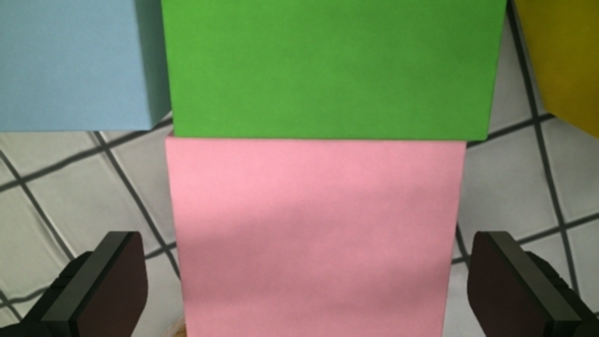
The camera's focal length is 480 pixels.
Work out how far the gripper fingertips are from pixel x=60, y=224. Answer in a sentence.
That's about 11.9 centimetres.
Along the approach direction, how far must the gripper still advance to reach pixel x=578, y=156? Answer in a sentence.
That'd be 5.6 centimetres.
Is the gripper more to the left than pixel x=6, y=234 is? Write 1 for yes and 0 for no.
0
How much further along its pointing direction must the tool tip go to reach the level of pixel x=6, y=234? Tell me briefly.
Pixel x=6, y=234: 6.1 centimetres.
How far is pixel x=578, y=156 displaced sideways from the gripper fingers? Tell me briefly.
From here, 10.3 centimetres right.
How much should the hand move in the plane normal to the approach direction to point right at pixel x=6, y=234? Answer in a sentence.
The sideways and vertical offset from the gripper's axis to pixel x=6, y=234 is 12.3 centimetres left and 2.9 centimetres down.
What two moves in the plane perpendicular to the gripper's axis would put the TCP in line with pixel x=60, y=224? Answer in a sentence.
The gripper should go 10.0 centimetres left and 2.4 centimetres down.
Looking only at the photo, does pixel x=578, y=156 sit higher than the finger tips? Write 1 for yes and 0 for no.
1.
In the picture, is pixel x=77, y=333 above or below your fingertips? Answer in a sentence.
Pixel x=77, y=333 appears below the fingertips in the picture.
